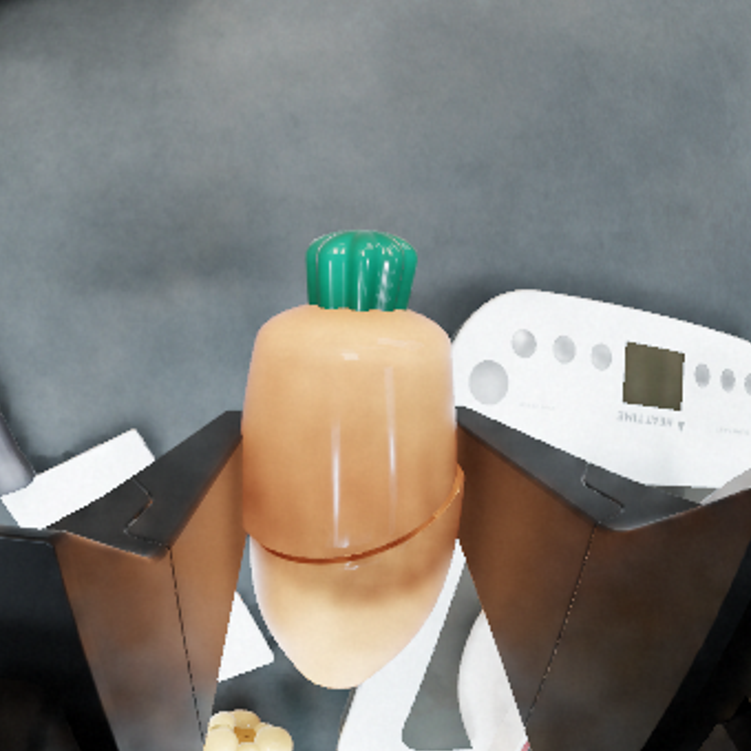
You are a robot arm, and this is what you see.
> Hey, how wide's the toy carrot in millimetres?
32 millimeters
